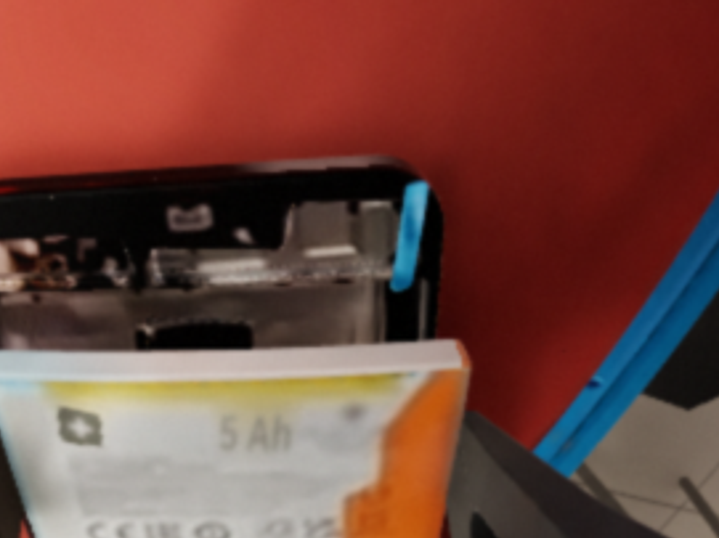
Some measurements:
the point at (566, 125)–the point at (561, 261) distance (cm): 2.3
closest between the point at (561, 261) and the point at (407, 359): point at (407, 359)
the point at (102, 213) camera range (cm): 10.1
